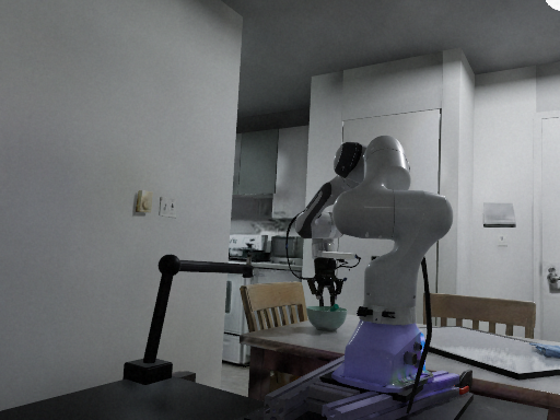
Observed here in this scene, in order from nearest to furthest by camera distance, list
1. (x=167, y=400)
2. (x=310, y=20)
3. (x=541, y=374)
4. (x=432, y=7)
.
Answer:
(x=167, y=400), (x=541, y=374), (x=432, y=7), (x=310, y=20)

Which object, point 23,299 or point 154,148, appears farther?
point 154,148

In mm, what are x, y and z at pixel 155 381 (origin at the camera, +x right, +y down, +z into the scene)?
(-276, 381, 995)

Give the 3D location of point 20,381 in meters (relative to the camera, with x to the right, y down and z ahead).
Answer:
(-0.975, 0.642, 1.677)

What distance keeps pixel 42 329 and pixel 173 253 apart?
2.400 ft

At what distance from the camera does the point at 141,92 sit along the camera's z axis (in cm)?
216.0

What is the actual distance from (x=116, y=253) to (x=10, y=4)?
41.73 inches

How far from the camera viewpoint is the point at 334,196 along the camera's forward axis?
143.8cm

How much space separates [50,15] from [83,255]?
97.8 cm

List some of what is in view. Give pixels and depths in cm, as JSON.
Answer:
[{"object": "blue cloth", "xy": [546, 348], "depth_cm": 126.9}, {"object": "white board", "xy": [496, 352], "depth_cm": 129.3}, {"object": "green bowl", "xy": [322, 318], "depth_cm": 155.8}, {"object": "chair", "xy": [286, 291], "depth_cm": 193.3}]

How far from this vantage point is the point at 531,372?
108.0 centimetres

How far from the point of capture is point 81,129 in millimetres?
1893

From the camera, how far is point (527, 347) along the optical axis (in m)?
1.398

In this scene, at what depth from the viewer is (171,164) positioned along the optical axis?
7.603ft

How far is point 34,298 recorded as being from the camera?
1.723 m

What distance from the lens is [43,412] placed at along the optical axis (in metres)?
0.790

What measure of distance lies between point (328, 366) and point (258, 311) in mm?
774

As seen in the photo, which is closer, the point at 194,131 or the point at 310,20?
the point at 194,131
